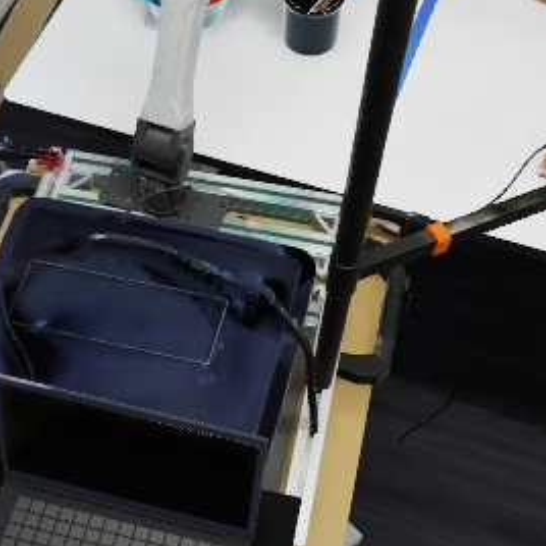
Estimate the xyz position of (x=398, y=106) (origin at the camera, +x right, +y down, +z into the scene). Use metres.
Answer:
(0.203, -0.267, 1.537)

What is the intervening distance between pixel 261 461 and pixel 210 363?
0.717ft

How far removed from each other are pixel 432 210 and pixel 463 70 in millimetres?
305

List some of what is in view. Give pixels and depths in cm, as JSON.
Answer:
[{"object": "laptop", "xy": [88, 512], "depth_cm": 94.7}]

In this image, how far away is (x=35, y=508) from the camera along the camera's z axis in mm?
946

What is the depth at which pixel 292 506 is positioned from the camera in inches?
38.50

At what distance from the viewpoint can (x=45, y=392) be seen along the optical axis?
2.869 ft

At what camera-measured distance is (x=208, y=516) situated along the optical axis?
927 mm

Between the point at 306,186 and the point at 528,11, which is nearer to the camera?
the point at 306,186

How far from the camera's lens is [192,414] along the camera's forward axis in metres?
1.020

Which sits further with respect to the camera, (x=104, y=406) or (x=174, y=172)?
(x=174, y=172)

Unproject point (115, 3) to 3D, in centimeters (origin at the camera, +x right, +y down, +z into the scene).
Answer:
(-28.8, -47.8, 166.2)

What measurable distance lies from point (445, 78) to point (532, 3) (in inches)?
9.69

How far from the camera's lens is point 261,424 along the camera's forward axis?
999mm

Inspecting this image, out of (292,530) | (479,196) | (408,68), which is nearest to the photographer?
(292,530)

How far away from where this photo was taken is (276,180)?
1.460 metres

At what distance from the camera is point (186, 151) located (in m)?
1.298

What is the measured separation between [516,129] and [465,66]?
15.6cm
